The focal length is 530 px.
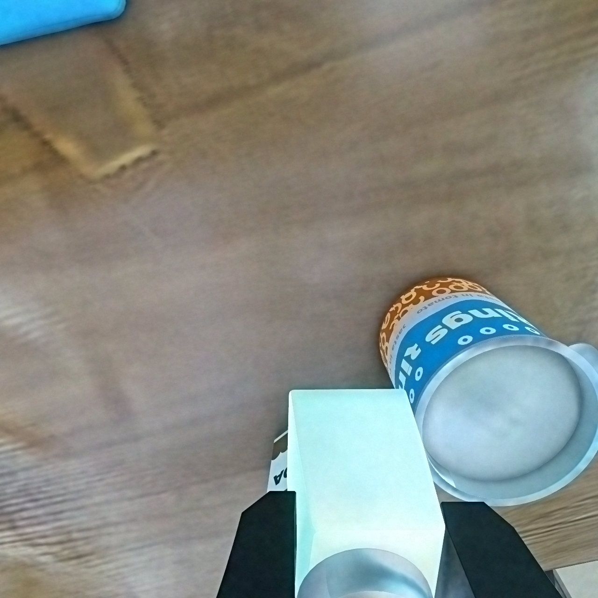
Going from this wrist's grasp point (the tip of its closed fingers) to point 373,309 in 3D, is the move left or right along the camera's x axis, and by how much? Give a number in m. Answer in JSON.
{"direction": "right", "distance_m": 0.021}

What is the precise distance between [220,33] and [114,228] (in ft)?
0.315

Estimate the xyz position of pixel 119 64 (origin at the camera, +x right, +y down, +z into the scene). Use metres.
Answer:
(-0.075, -0.098, 0.223)

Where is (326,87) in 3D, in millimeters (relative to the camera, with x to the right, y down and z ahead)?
(12, -89, 226)

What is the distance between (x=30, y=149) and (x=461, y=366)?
0.202 metres

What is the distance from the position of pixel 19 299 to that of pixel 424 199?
0.196 metres

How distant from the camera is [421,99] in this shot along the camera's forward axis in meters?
0.227

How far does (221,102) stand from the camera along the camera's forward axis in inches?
8.96

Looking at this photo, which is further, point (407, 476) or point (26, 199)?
point (26, 199)

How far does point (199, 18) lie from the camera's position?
218mm

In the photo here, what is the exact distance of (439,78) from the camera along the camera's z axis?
0.225m

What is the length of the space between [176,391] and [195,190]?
0.101 metres

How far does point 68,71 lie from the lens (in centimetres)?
22.4

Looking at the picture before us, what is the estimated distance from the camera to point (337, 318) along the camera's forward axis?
258 millimetres

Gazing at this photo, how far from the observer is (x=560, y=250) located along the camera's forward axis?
0.812 feet

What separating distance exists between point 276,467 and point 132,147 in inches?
6.27

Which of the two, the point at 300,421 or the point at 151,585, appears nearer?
the point at 300,421

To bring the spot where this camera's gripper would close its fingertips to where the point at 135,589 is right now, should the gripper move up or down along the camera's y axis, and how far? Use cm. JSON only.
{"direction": "down", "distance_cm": 11.8}

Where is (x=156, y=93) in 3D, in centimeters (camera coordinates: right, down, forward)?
(-6.0, -8.7, 22.7)

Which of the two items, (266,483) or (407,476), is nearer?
(407,476)

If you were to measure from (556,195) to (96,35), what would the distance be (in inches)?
8.24

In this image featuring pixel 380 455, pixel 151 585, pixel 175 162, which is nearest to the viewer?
pixel 380 455

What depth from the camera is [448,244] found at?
0.809ft

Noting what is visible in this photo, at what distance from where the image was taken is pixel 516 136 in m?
0.232

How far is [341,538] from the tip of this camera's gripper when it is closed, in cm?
1.6

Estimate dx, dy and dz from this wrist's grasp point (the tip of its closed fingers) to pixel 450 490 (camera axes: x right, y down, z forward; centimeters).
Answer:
(3.9, 1.7, 6.7)

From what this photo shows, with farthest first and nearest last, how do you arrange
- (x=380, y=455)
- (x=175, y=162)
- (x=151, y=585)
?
(x=151, y=585), (x=175, y=162), (x=380, y=455)
